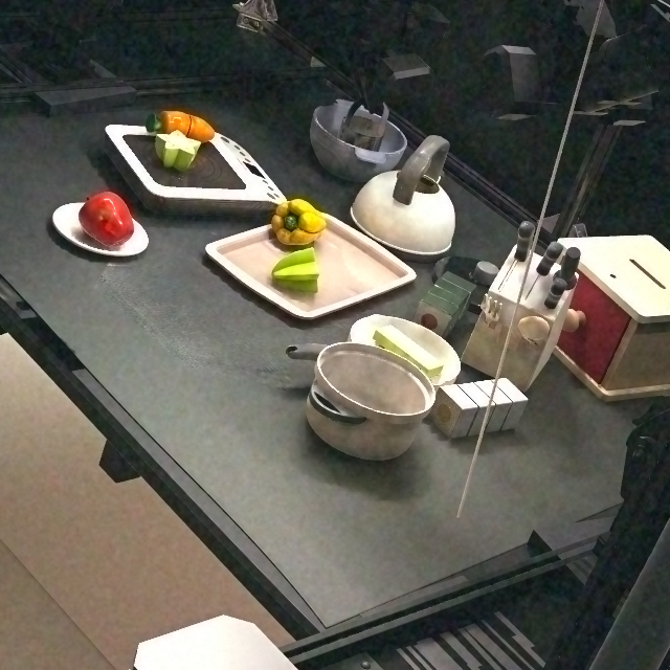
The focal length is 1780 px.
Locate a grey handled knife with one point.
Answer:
(525, 246)

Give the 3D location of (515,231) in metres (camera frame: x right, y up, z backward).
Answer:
(0.219, 0.125, -2.158)

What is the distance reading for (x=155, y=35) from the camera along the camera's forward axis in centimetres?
232.3

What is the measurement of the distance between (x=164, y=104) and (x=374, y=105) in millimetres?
257

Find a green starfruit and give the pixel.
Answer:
(293, 274)

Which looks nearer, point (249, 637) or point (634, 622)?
point (634, 622)

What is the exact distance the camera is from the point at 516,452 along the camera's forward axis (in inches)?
67.99

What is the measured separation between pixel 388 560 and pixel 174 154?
59.7cm

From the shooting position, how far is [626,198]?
2078 mm

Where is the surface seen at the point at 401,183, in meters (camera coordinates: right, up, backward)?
(0.074, 0.167, -1.965)

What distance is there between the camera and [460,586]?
4.861ft

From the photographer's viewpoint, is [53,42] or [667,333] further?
[53,42]

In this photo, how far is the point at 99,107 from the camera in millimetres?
2077

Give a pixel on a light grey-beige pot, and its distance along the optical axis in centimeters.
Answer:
(344,410), 159.3 centimeters

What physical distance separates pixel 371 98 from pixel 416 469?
1.970 ft

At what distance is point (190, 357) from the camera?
1.685 metres

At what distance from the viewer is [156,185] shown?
1.885m

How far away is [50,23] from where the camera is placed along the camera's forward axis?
2.038 meters

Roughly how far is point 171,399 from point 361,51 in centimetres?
63.8

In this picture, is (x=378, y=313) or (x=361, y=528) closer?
(x=361, y=528)
